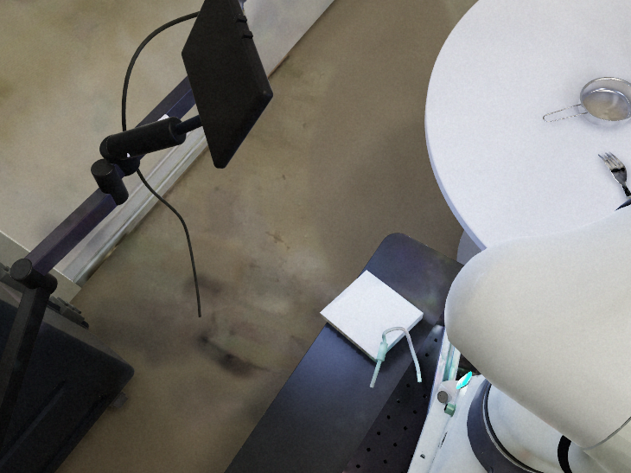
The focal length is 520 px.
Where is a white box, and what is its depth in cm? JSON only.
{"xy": [357, 313], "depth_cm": 74.3}
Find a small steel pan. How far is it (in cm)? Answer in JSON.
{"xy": [602, 101], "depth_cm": 94.9}
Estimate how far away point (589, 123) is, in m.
0.937
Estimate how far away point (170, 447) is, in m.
1.559
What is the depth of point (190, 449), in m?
1.546
